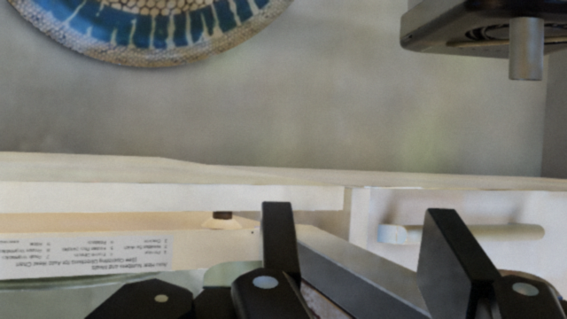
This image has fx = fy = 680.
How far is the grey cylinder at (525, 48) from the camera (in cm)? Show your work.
Actual size ≈ 5.2 cm
Edge pixels: (525, 80), (527, 17)
Apparent size = √((527 - 525)² + (80 - 17)²) = 63 px
Distance = focal length × actual size / apparent size = 680 × 5.2 / 63 = 56.1 cm
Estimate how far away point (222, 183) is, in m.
0.481
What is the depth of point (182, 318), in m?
0.112
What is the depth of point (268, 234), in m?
0.146
